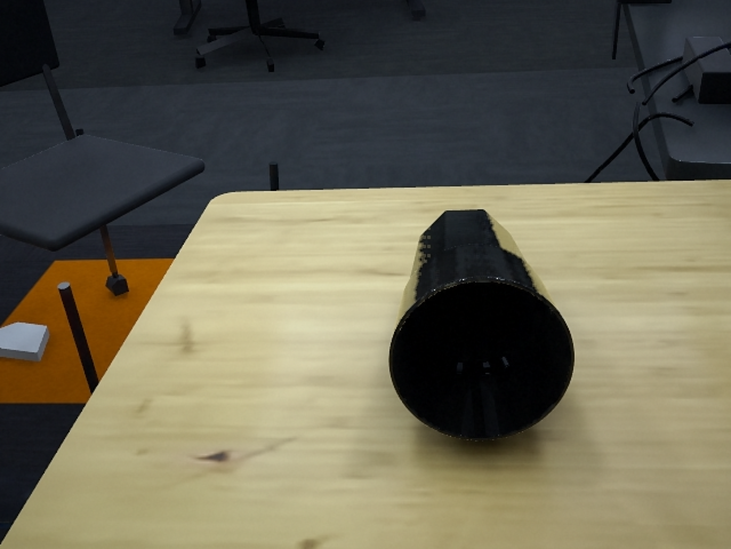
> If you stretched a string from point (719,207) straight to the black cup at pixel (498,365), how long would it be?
~245 mm
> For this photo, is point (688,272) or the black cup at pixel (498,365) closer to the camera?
the black cup at pixel (498,365)
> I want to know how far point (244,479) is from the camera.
~338 mm
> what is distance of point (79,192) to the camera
~1457 mm
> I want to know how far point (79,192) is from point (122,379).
~1141 mm
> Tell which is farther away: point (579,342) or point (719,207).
point (719,207)
